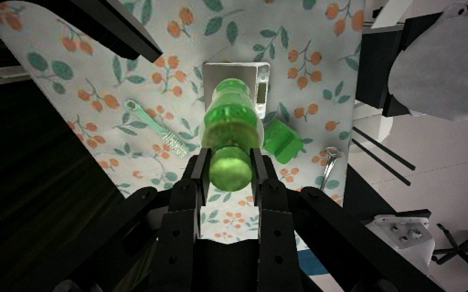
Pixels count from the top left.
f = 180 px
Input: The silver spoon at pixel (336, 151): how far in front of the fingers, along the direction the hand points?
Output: ~234 mm
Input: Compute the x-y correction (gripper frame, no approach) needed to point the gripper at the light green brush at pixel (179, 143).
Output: Left: 121 mm, then down: 115 mm
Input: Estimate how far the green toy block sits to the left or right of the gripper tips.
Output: Right: 101 mm
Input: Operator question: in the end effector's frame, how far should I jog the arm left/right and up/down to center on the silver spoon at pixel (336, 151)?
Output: Right: 235 mm, then down: 131 mm
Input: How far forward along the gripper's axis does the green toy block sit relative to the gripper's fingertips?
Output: ~194 mm
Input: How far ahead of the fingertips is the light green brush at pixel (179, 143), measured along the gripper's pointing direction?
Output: ~242 mm
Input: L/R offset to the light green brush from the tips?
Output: Left: 121 mm
